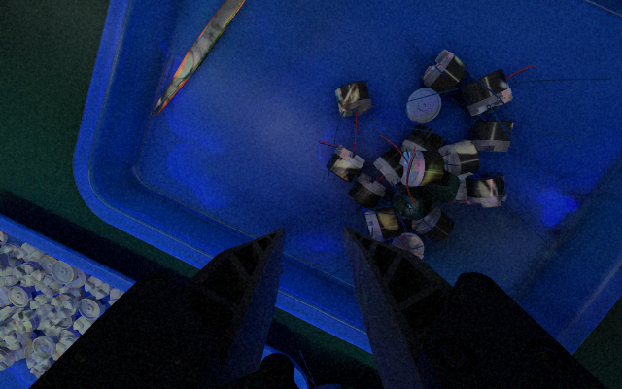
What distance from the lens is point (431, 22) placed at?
0.508 ft

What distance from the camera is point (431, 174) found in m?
0.135

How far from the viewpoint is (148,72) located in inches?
6.73

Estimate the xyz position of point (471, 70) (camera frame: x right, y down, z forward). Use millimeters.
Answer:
(97, -75, 157)

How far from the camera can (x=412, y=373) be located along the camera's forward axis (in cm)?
4.7

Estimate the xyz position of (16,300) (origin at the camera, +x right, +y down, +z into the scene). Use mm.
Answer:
(-254, 91, 223)

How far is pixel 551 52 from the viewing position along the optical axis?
0.151 meters

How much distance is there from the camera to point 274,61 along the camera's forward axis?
0.555 feet

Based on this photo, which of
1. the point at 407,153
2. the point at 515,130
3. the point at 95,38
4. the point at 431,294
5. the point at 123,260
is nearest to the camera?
the point at 431,294

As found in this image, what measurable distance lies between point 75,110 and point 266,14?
0.523 feet

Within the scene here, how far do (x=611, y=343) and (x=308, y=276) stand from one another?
215 mm

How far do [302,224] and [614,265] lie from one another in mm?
179

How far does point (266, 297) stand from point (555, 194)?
7.52 inches

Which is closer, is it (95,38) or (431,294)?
(431,294)

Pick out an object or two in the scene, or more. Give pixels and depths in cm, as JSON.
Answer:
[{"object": "blue tray", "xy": [41, 242], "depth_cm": 18.2}, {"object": "round cap", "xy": [422, 109], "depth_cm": 15.9}, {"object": "small wired component", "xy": [412, 194], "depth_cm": 14.8}, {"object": "small capped cylinder", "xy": [484, 192], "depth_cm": 14.5}]

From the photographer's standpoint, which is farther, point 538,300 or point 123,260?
point 123,260

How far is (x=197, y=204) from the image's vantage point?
193mm

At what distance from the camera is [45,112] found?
7.75 inches
